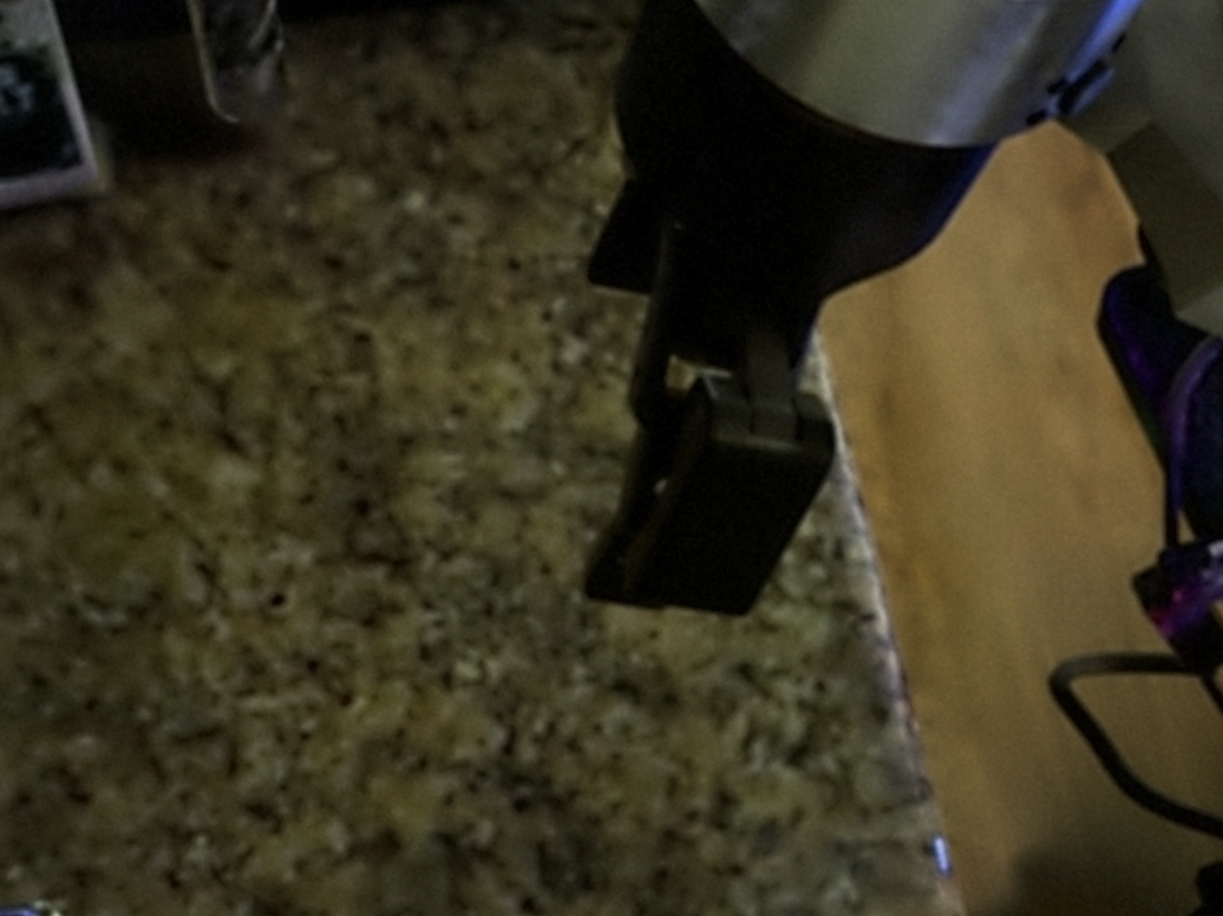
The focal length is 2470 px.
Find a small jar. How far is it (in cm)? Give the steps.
Position in the image: (254, 68)
Opposite edges: (199, 59), (282, 42)
Apparent size = sqrt((282 - 199)^2 + (59 - 42)^2) = 85 px
True size: about 3.3 cm
Distance = focal length * true size / apparent size = 2470 * 3.3 / 85 = 95.9 cm
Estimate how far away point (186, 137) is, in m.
0.997
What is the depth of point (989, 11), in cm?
41.3
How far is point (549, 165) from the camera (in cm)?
99.2
